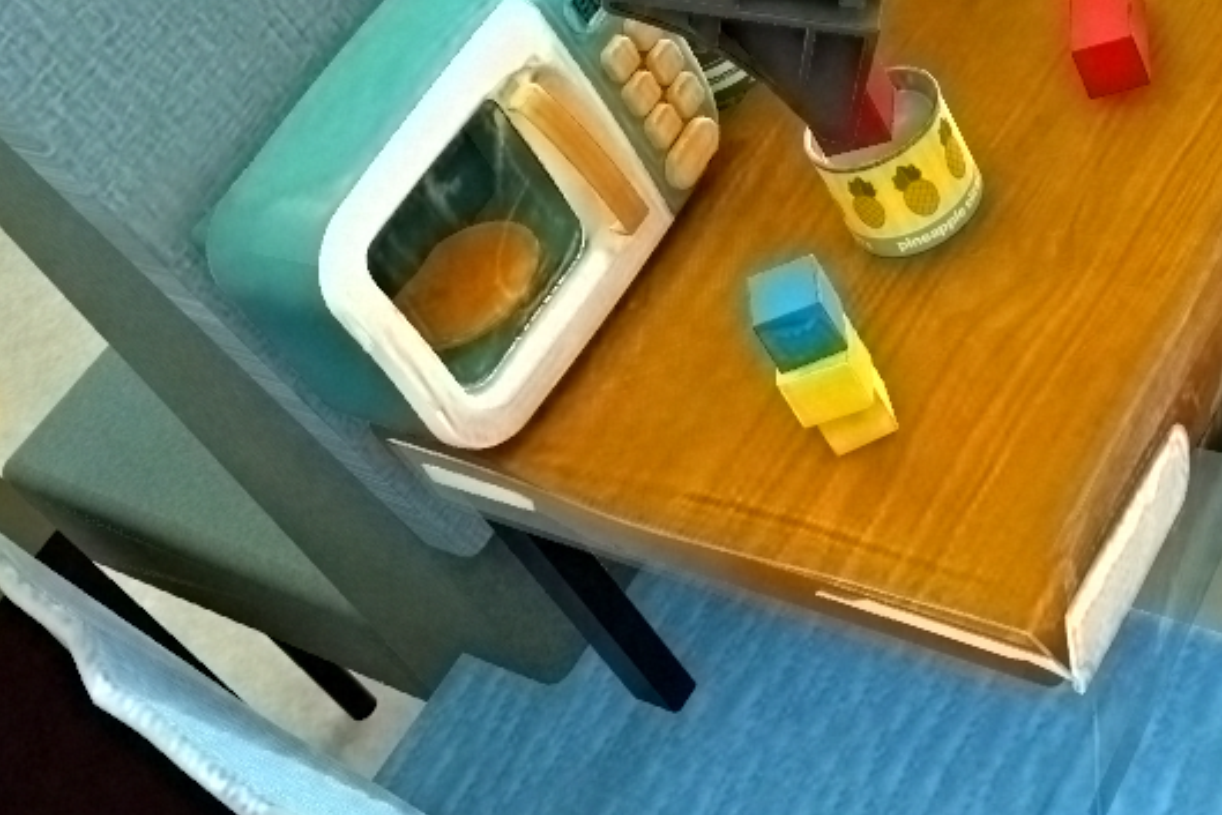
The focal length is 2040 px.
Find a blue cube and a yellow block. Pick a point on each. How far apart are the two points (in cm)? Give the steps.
Blue cube: at (795, 335), depth: about 79.4 cm
Yellow block: at (839, 389), depth: about 81.0 cm
Difference across the image: about 2.7 cm
Depth difference = 81.0 - 79.4 = 1.6 cm
Distance = sqrt(difference across the image^2 + depth difference^2) = sqrt(2.7^2 + 1.6^2) = 3.1 cm
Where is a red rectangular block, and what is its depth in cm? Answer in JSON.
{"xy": [1093, 28], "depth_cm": 92.3}
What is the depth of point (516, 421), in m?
0.925
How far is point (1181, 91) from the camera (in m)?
0.918
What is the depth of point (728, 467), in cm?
87.2
